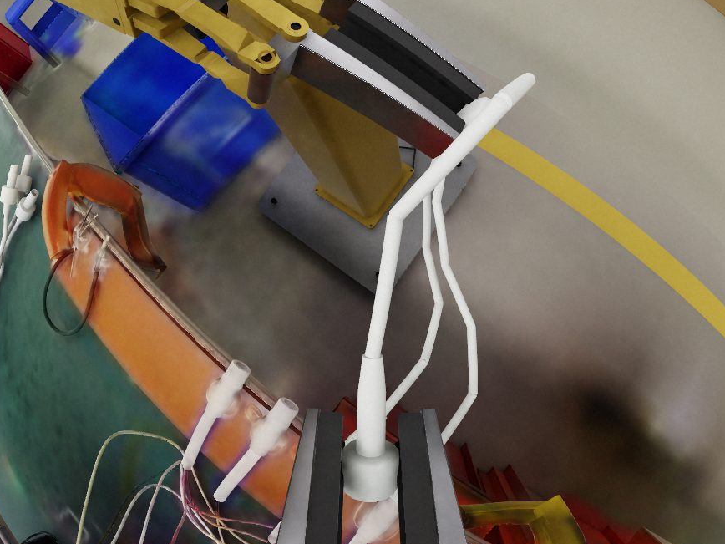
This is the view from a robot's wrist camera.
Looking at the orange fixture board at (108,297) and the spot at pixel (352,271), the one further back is the spot at pixel (352,271).
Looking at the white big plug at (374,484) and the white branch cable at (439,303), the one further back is the white branch cable.
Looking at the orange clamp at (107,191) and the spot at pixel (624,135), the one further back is the spot at pixel (624,135).
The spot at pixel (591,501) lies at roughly 0.770 metres from the camera.
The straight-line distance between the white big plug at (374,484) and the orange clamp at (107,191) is 0.336 metres.
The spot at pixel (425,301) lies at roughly 0.940 metres from the camera.
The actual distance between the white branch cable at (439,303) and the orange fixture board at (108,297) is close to 0.228 metres.
